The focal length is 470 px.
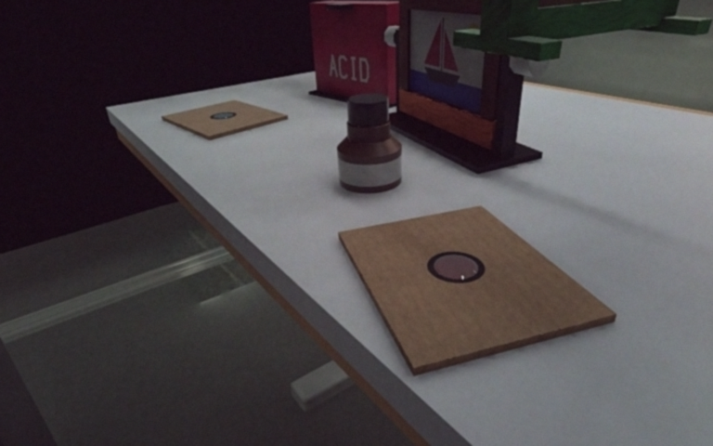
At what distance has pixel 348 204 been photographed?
354 millimetres

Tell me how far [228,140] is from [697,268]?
424mm

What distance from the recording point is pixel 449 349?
8.18 inches

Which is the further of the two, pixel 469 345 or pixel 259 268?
pixel 259 268

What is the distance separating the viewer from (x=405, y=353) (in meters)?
0.208

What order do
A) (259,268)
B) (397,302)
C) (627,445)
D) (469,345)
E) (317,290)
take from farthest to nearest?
(259,268), (317,290), (397,302), (469,345), (627,445)

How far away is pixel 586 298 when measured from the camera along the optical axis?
235 millimetres

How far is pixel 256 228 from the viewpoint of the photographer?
1.077 ft

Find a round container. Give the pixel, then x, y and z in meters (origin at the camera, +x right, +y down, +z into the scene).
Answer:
(381, 168), at (0.019, -0.041, 0.360)

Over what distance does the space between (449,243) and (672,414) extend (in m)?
0.139

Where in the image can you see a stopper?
[364,104]

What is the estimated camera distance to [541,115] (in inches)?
21.05

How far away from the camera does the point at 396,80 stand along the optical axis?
52.7 cm

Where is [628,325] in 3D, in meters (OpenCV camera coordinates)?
(0.129, 0.049, 0.224)

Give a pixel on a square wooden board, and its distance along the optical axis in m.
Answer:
[487, 282], 0.250 m

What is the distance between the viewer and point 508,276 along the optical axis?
0.835 feet

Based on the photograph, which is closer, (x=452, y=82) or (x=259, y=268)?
(x=259, y=268)

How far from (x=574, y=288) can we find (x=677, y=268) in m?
0.070

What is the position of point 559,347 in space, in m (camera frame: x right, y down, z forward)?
(0.092, 0.057, 0.213)

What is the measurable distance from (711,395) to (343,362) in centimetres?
16.3
